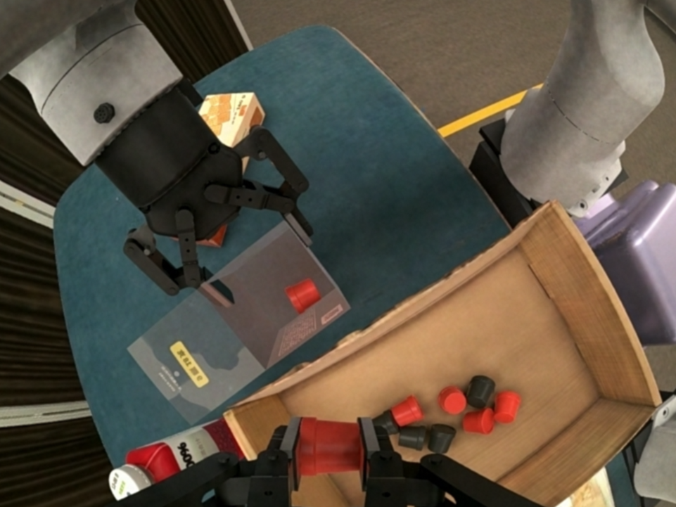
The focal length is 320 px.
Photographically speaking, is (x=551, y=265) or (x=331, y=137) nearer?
(x=551, y=265)

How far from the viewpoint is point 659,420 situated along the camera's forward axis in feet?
0.80

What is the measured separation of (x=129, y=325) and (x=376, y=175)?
1.395 feet

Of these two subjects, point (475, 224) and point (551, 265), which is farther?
point (475, 224)

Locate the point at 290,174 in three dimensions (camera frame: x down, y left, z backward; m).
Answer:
(-0.057, 0.034, -0.225)

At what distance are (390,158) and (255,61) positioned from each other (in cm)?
33.2

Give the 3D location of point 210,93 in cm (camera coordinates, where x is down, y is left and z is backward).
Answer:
(-29.3, 23.1, -50.3)

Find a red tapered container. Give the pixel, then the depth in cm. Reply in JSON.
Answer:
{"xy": [326, 444], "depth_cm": 12.3}

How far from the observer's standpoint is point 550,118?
10.36 inches

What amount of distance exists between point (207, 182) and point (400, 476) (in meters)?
0.20

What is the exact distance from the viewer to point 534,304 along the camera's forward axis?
1.096 ft

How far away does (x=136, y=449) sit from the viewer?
8.62 inches

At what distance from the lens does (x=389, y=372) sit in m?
0.34

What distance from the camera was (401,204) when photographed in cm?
39.4

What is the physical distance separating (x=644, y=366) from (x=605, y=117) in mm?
240

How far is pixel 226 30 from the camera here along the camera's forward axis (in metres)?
1.12

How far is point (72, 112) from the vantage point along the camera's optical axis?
11.8 cm
